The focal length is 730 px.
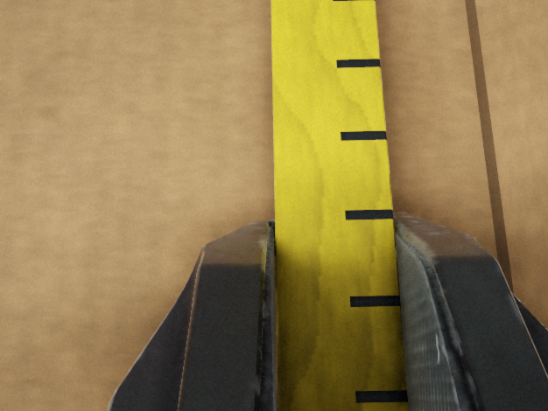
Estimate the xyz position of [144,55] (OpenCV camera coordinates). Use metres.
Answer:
(-0.024, -0.028, 0.135)

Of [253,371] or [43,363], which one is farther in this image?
[43,363]

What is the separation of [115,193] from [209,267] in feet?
0.171

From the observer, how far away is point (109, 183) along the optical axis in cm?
12.5

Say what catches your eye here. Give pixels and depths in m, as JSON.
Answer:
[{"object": "ruler", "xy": [321, 240], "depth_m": 0.097}]

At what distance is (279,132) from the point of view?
0.338 ft

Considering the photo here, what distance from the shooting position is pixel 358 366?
0.296ft

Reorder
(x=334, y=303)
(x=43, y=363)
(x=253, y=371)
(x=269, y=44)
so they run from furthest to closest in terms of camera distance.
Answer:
(x=269, y=44), (x=43, y=363), (x=334, y=303), (x=253, y=371)

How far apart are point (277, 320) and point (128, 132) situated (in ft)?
0.173

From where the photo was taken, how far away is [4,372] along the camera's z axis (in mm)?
114

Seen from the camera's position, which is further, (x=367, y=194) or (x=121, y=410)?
(x=367, y=194)

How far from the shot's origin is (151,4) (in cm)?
13.9

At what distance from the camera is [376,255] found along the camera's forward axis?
9.6 cm

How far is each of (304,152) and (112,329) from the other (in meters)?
0.043

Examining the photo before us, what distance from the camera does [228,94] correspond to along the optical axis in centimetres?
13.2

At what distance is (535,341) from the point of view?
7.5cm

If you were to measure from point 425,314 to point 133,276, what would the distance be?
5.8 centimetres

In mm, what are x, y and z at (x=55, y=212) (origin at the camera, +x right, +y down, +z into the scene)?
(-37, 1, 124)
